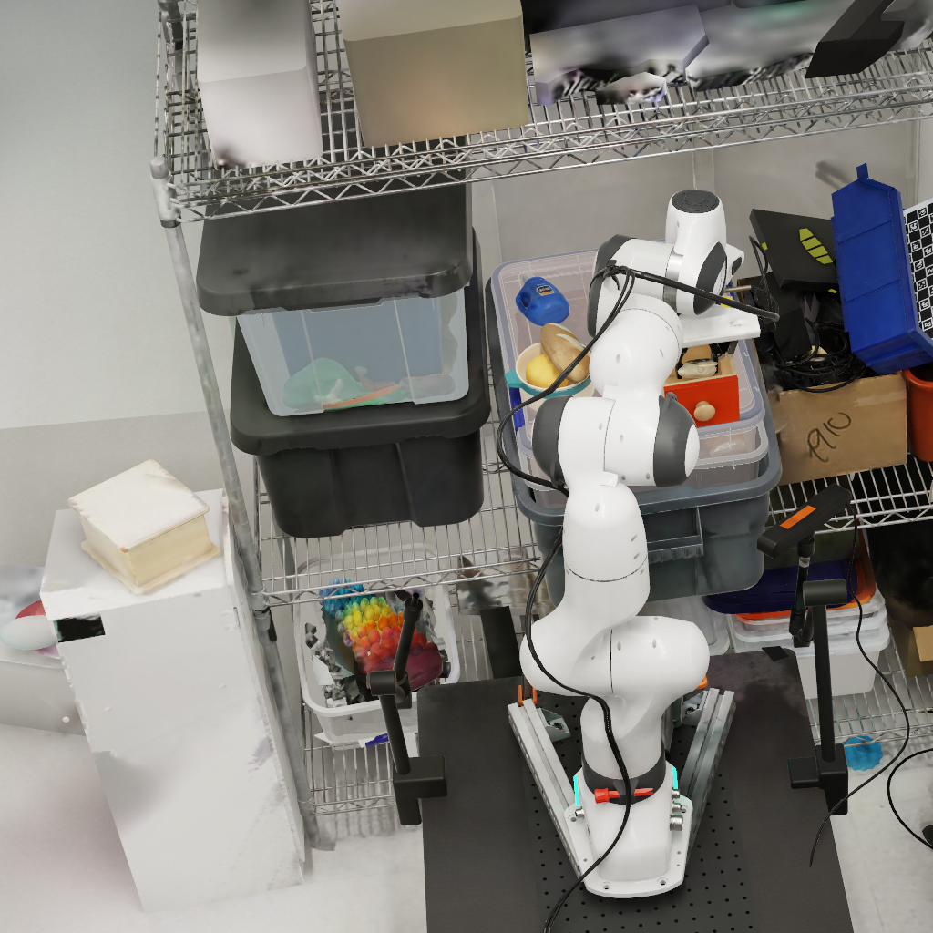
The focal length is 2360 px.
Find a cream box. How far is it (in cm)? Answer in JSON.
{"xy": [140, 532], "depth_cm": 380.7}
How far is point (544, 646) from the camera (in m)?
3.178
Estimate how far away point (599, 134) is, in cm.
340.6
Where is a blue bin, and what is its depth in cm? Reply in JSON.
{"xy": [886, 340], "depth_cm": 382.4}
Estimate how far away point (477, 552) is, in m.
4.009
